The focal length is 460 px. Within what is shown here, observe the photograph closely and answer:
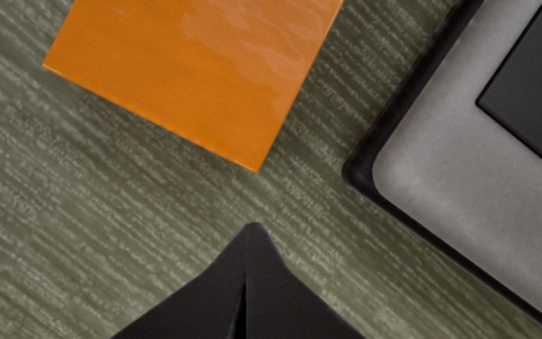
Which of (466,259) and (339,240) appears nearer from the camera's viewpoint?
(466,259)

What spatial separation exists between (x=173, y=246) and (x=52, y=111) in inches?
9.84

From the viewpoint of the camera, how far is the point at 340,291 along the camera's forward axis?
0.711 m

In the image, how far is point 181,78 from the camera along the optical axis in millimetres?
500

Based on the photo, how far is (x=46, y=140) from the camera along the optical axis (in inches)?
24.78

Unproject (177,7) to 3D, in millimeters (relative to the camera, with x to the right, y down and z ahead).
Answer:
(-101, -175, 495)

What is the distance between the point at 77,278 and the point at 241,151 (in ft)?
1.068

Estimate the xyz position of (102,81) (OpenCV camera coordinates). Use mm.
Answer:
(-178, -93, 488)

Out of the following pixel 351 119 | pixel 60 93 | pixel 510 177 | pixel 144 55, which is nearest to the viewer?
pixel 144 55

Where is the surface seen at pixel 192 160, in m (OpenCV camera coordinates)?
(-0.113, -0.013, 0.662)

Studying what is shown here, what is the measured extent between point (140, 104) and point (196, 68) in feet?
0.239

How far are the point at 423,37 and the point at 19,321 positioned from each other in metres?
0.719

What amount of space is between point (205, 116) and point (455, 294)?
509mm

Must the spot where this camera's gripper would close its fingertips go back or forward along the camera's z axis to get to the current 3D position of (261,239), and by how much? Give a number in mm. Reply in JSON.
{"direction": "back", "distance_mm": 19}

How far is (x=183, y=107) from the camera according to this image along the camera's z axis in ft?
1.646

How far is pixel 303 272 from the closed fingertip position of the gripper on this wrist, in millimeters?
603

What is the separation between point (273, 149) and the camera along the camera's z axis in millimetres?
679

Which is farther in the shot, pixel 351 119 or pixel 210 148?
pixel 351 119

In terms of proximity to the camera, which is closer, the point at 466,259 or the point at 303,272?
the point at 466,259

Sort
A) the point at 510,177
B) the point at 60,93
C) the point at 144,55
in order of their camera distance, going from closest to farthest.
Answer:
the point at 144,55 < the point at 510,177 < the point at 60,93

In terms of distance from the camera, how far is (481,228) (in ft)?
1.739

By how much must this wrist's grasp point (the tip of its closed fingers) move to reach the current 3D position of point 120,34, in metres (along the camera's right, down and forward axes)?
(-0.156, -0.162, 0.374)

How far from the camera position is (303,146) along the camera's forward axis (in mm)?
686

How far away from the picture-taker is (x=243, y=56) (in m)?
0.508

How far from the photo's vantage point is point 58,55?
0.479 metres

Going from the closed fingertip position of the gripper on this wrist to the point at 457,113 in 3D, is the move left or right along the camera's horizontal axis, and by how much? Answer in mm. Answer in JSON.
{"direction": "right", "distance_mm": 214}

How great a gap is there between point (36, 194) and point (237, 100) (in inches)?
12.96
